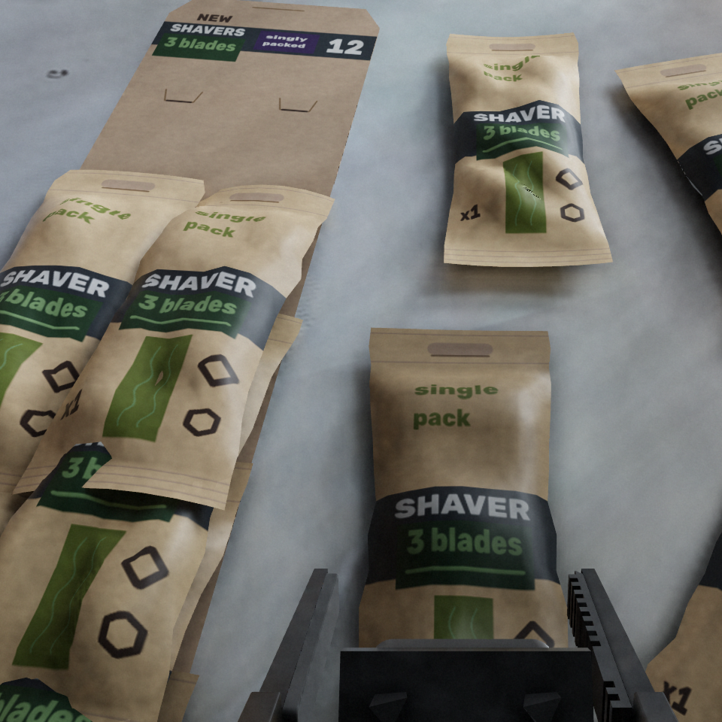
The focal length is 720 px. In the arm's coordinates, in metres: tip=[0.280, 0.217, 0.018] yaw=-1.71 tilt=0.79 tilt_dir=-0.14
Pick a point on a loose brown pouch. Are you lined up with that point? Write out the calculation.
Loose brown pouch: at (480, 481)
Spot straight below the gripper: (454, 601)
Gap right in the image ~ 0.009 m
Gap up in the image ~ 0.037 m
Image right, in the arm's axes = (cos(yaw), sin(yaw)) = (cos(-1.71), sin(-1.71)) = (-0.139, -0.990)
Image up, in the arm's axes = (-sin(yaw), cos(yaw)) = (0.990, -0.139)
Move = gap right * image right + gap up * image up = 0.009 * (-0.139, -0.990) + 0.037 * (0.990, -0.139) = (0.035, -0.014) m
New position = tip + move = (0.280, 0.217) + (0.035, -0.014) = (0.315, 0.203) m
Length of the move = sqrt(0.035**2 + (-0.014)**2) = 0.038 m
Lined up (within 0.02 m)? 0.038 >= 0.02, so no
